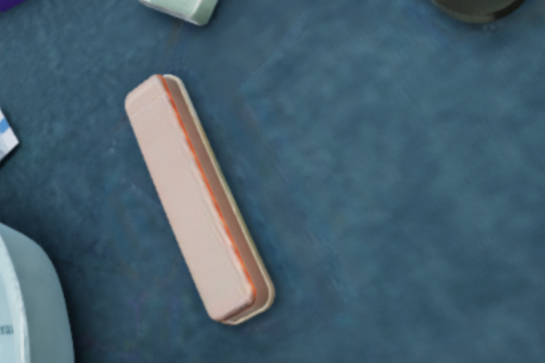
- In the real world, how wide is the pink case located at [209, 245]?
[a] 7 cm
[b] 5 cm
- b
- So how far away from us is the pink case located at [209, 245] in this picture?
[a] 43 cm
[b] 20 cm
- a
